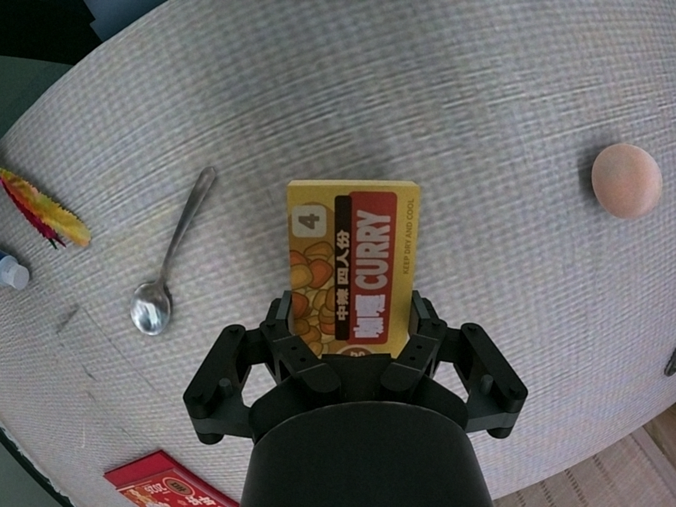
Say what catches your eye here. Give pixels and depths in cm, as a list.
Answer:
- silver metal spoon (147, 311): 27.7 cm
- feather shuttlecock (30, 198): 22.5 cm
- light brown egg (632, 197): 17.9 cm

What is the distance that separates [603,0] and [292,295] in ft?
1.202

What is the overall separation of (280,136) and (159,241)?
13.5cm

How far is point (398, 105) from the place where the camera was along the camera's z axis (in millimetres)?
222

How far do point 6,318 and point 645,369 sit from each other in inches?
34.41

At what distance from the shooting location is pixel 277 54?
21.0cm

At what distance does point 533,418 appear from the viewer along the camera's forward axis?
0.323 meters

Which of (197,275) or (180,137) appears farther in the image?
(197,275)

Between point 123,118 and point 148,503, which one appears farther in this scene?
point 148,503

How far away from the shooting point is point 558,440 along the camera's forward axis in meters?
0.342

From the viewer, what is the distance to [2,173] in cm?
21.5

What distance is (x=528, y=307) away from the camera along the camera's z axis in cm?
27.3

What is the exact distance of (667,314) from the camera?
0.914ft

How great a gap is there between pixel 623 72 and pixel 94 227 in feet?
1.657

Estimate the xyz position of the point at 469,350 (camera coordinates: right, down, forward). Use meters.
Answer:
(0.063, 0.046, 0.148)

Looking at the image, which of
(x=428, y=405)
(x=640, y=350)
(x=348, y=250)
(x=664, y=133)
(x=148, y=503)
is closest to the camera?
(x=428, y=405)

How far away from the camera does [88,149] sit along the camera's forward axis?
0.230 m

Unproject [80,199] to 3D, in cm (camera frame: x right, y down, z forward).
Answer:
(-23.6, -4.9, 24.5)
